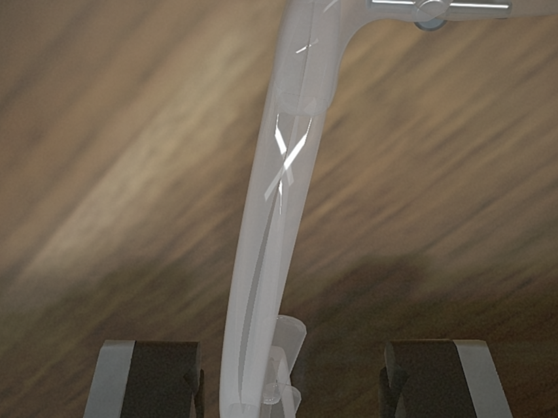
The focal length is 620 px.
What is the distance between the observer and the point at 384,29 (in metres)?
0.088

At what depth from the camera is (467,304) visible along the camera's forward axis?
0.127 m

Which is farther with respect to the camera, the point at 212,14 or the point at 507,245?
the point at 507,245

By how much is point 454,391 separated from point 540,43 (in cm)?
5.2

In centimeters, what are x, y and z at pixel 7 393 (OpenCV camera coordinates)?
(-6.5, 4.4, 14.6)

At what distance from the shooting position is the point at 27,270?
11.9 centimetres

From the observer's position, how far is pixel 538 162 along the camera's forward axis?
0.104 metres

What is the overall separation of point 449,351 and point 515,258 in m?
0.035

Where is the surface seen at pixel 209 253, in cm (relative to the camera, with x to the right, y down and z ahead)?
(-1.3, 0.9, 11.7)

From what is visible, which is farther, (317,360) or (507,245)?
(317,360)

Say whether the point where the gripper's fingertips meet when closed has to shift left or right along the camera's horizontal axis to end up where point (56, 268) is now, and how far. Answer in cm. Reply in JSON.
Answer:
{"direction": "left", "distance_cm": 4.5}

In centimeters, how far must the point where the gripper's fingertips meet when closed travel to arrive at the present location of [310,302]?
2.6

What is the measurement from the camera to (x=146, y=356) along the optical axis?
0.296ft

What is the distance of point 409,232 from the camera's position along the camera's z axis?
114mm

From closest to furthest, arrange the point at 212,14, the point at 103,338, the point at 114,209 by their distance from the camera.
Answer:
the point at 212,14
the point at 114,209
the point at 103,338

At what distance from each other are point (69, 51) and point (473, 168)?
6.7 cm

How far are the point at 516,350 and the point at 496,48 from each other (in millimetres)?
75

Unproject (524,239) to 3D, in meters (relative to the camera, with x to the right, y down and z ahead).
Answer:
(0.046, 0.006, 0.116)

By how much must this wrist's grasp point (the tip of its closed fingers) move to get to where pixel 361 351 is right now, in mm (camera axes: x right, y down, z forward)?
(16, 7, 36)

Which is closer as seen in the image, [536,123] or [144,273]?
[536,123]

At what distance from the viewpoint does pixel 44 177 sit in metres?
0.104

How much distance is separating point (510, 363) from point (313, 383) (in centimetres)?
4.5

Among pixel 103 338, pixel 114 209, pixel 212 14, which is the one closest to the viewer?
pixel 212 14

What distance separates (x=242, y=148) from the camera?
0.101 m

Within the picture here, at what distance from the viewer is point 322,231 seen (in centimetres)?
11.3
